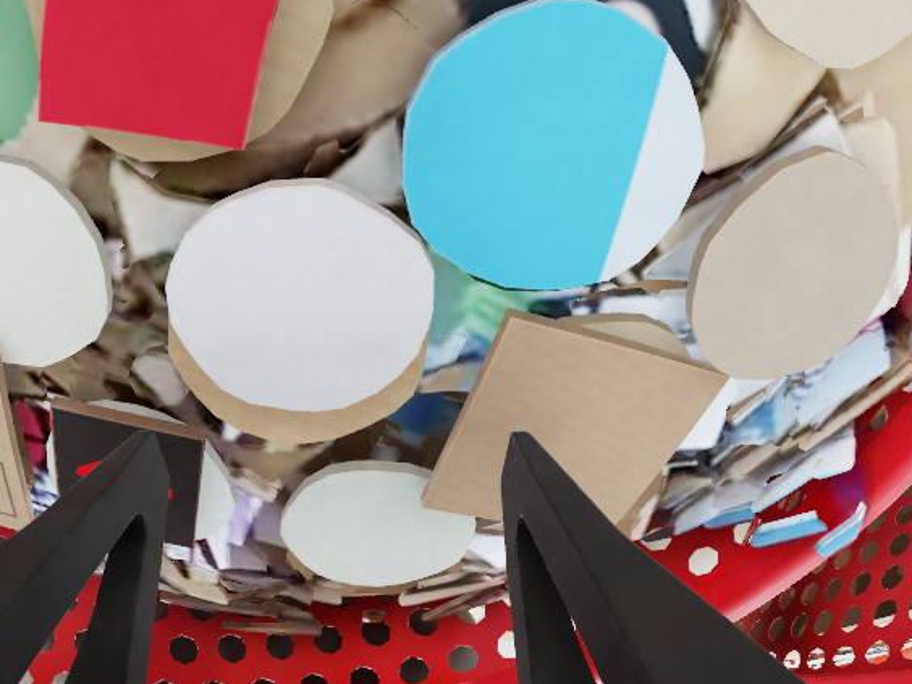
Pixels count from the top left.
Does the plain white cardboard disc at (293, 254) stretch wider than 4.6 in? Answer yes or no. No.
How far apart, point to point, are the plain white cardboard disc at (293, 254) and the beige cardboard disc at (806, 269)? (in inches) 4.1 in.
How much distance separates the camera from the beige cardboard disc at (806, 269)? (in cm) 10.5 cm.
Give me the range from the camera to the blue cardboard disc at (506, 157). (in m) 0.099 m.
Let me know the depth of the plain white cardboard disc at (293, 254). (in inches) 4.4 in.
